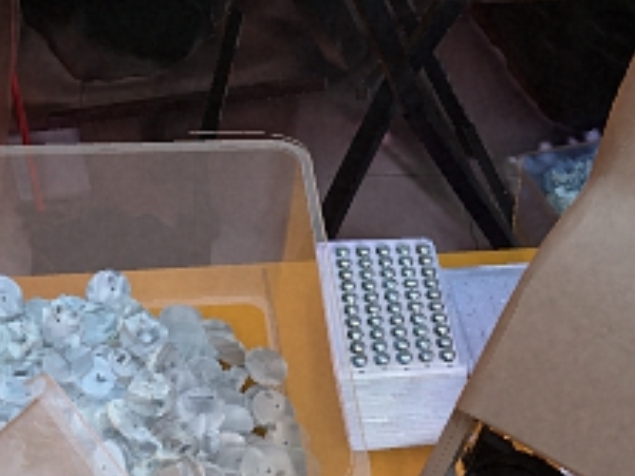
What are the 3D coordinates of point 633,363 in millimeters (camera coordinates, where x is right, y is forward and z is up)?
(133, 483, -54)

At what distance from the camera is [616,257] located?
490 mm

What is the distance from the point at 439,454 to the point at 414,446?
0.328m

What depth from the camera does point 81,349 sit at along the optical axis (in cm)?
78.7

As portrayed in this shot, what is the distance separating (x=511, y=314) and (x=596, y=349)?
0.129 ft

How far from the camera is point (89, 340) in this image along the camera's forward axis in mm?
839

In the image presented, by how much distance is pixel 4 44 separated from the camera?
6.069 feet

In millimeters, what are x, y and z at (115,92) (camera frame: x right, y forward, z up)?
(-337, 1994, 246)

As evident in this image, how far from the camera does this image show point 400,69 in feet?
4.547

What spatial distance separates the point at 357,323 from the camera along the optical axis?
0.821 meters

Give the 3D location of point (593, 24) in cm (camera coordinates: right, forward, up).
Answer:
(52.5, 213.5, 40.5)

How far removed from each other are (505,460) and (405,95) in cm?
93.4

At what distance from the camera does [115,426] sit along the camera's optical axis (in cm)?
75.2

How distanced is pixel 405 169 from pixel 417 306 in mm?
1079

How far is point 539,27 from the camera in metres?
2.125

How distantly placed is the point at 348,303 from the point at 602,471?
14.36 inches

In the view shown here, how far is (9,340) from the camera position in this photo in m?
0.807
